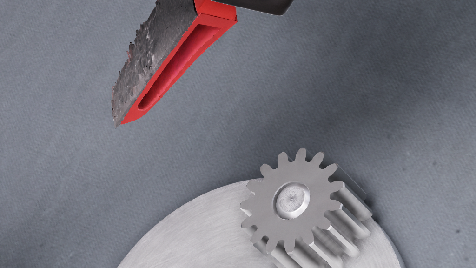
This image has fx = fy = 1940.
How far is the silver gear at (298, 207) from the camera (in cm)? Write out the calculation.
True size ~ 4.4 cm
Edges: (264, 177), (355, 257)
Apparent size = sqrt((355 - 264)**2 + (257 - 177)**2) = 121 px
Distance from the camera = focal length * true size / apparent size = 1940 * 4.4 / 121 = 70.5 cm
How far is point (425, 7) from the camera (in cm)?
75.2
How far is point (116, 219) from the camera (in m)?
0.778
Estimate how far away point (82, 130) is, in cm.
80.8
